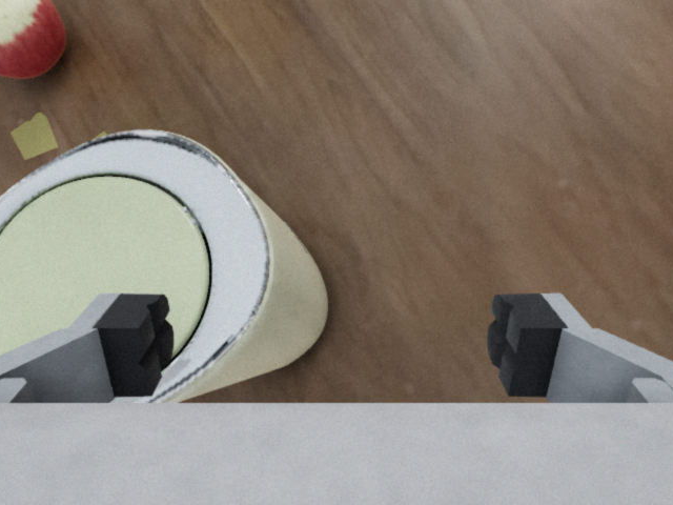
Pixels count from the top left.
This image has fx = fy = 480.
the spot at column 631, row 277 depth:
30.0 cm
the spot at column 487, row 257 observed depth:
31.8 cm
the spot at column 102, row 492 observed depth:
5.2 cm
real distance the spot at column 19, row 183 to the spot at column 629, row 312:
33.6 cm
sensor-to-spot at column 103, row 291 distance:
19.6 cm
